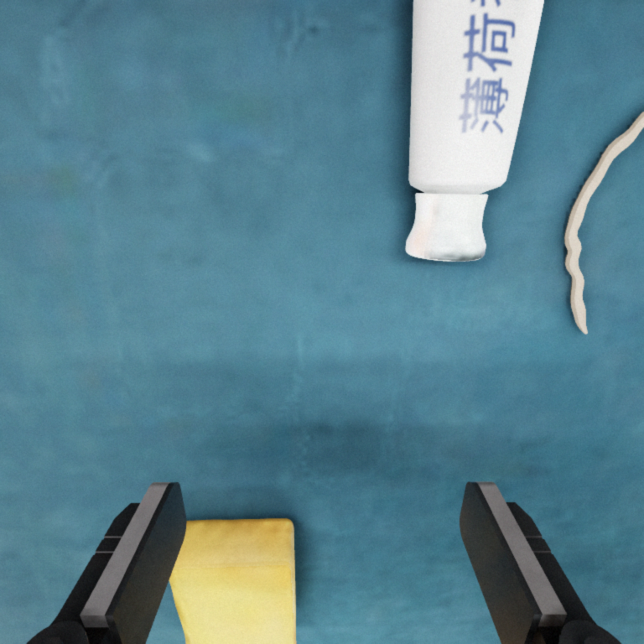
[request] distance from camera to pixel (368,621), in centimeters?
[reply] 26.8 cm, roughly.
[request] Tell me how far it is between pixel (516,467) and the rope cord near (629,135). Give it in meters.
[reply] Straight line: 0.170 m.
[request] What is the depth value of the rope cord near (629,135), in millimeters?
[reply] 144 mm or so.
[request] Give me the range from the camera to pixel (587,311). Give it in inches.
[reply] I'd say 7.0 in.
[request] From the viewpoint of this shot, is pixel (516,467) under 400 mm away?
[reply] Yep.
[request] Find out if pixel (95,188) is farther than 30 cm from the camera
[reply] Nope.
